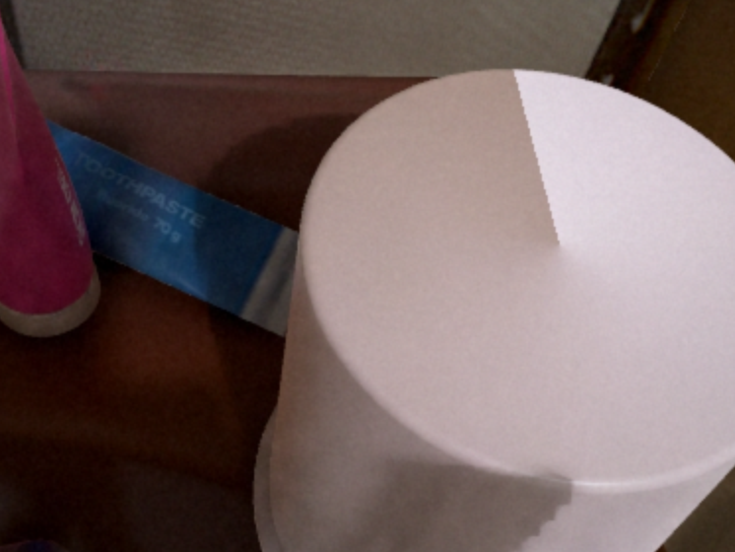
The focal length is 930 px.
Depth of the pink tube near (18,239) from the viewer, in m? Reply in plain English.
0.229 m or so.
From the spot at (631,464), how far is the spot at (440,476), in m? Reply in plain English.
~0.029 m
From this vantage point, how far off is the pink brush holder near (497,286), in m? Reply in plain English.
About 0.157 m from the camera.
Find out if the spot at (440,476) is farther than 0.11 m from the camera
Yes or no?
Yes.
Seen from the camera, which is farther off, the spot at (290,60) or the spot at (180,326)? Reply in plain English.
The spot at (290,60) is further away.
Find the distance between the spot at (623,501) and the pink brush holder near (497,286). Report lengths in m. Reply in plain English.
approx 0.040 m
